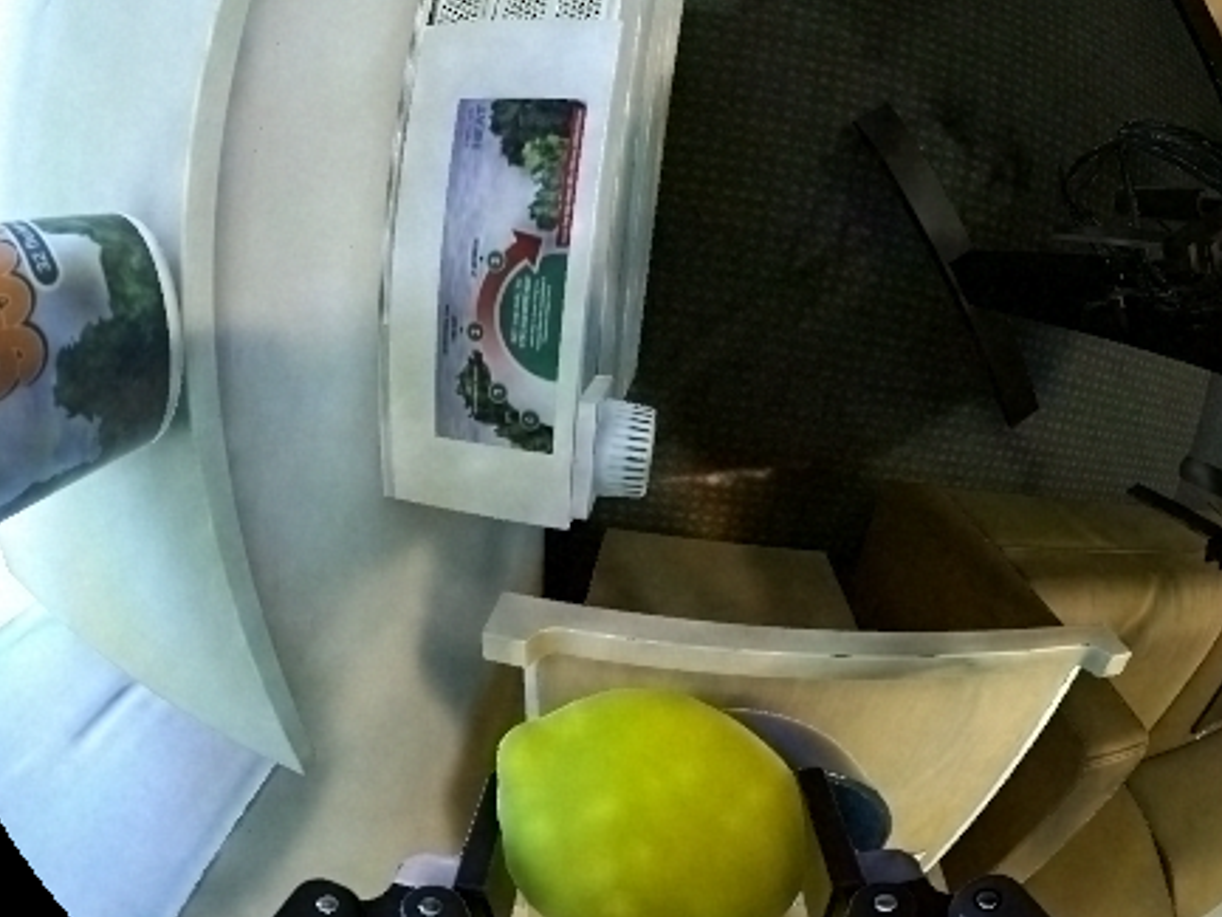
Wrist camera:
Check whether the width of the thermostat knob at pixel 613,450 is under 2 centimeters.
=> No
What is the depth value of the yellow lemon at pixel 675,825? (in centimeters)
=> About 7.4 centimeters.
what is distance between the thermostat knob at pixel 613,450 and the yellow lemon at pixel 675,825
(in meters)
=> The distance is about 0.257 meters.
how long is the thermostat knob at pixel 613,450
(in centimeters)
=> I'd put the thermostat knob at pixel 613,450 at 5.9 centimeters.
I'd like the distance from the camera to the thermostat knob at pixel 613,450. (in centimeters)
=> Somewhere near 32.4 centimeters.
